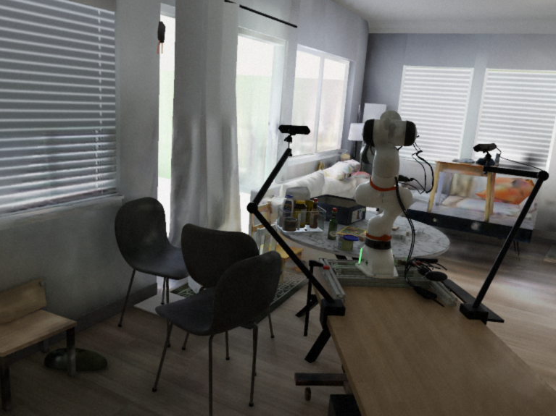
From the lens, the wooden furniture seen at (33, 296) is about 246 cm away.
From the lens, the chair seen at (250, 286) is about 206 cm away.
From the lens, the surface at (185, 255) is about 263 cm away.
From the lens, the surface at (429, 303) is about 190 cm away.
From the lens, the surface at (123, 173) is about 297 cm away.
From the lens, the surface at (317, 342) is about 276 cm away.
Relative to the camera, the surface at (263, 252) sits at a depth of 357 cm.
